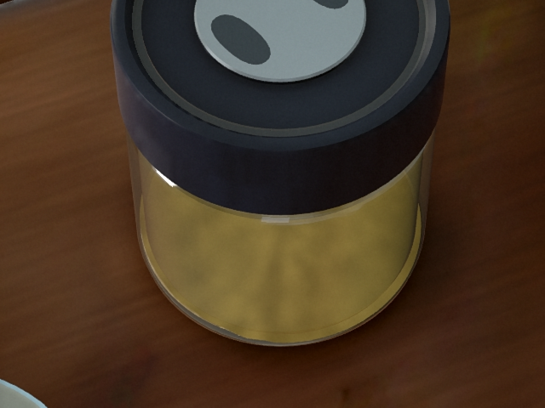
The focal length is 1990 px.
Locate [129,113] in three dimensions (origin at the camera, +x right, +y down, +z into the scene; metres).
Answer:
(-0.038, -0.024, 0.524)

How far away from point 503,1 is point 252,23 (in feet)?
0.536

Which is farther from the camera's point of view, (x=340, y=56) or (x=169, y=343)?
(x=169, y=343)

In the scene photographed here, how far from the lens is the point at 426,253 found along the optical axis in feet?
1.985

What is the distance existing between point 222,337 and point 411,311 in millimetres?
57

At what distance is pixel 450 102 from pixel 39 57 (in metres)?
0.134

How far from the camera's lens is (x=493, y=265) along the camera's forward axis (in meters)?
0.602

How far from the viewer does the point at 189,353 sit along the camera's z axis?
58.6 centimetres

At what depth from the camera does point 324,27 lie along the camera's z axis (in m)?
0.518

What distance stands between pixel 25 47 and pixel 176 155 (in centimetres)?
15.2

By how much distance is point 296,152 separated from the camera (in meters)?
0.498

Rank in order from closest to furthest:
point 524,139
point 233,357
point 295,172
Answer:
point 295,172 < point 233,357 < point 524,139

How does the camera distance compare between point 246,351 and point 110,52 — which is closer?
point 246,351

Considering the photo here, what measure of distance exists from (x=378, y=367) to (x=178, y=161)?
0.105 metres

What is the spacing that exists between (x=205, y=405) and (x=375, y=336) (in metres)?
0.055

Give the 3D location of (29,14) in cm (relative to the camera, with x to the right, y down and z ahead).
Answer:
(-8.0, -6.3, 65.8)

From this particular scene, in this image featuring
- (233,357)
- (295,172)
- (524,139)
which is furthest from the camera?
(524,139)

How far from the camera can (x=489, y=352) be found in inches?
23.06

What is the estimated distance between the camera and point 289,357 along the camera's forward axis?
1.920 ft

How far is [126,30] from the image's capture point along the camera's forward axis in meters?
0.519

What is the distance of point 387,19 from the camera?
52.3 centimetres

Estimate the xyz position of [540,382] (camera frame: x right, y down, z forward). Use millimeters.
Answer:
(78, 52, 580)

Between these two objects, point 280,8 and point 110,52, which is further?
point 110,52
